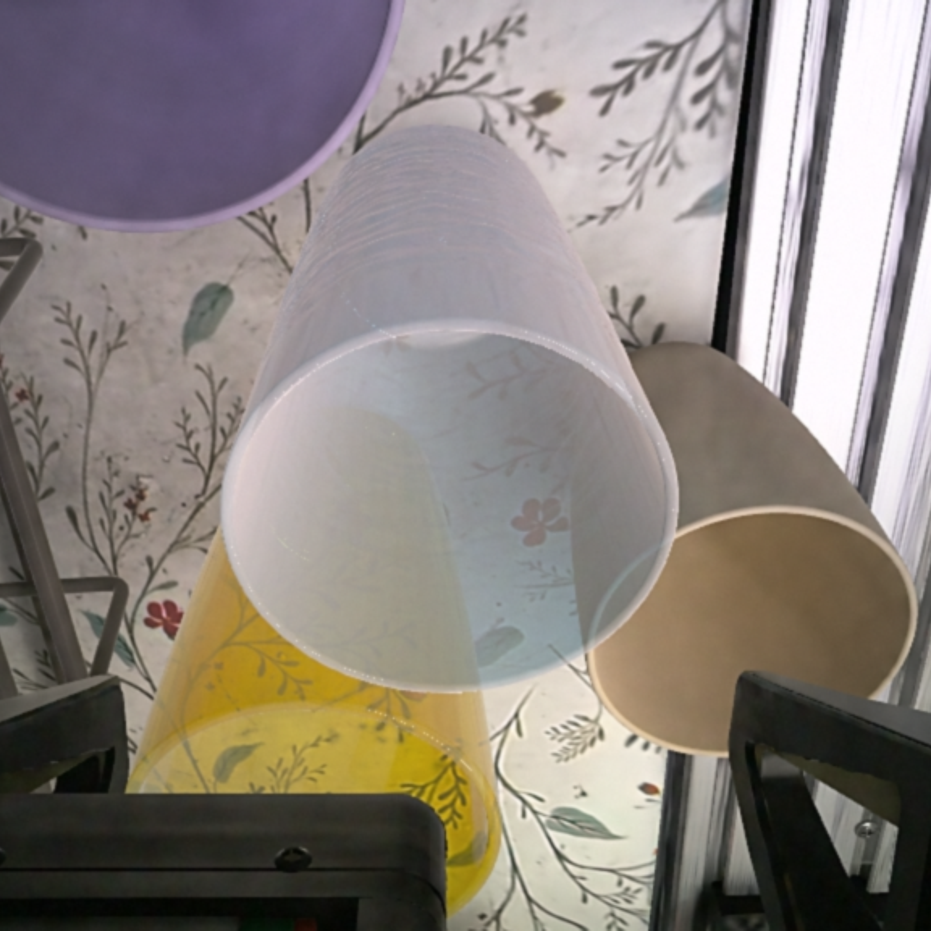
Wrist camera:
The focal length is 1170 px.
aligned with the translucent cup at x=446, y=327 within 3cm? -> No.
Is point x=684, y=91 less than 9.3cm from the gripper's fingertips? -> No.
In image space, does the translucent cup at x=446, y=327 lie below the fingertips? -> No.
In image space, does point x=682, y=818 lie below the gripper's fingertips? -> Yes.
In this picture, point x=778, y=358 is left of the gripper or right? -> Right, no doubt.
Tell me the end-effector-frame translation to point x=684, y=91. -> The fingertips will meet point x=684, y=91 after a gripper-frame move of 6.7cm right, 9.1cm up and 16.7cm forward.
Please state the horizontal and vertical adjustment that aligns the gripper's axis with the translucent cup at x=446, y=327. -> You'd move 0.3cm right and 5.4cm up.
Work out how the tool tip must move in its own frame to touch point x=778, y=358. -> The gripper should go 10.8cm right, 1.2cm up and 19.7cm forward.
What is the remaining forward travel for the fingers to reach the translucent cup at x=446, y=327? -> Around 3.1cm forward.
